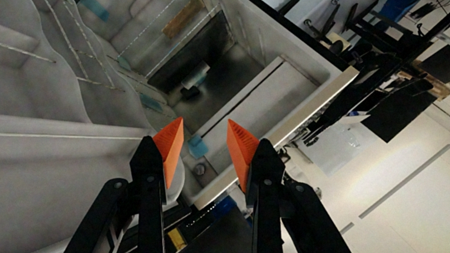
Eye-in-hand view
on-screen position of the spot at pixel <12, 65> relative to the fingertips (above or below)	above
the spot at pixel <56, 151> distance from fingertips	0.252 metres
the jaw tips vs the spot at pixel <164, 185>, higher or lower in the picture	higher
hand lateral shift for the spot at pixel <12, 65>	left by 0.353 metres
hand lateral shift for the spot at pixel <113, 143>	left by 0.167 metres
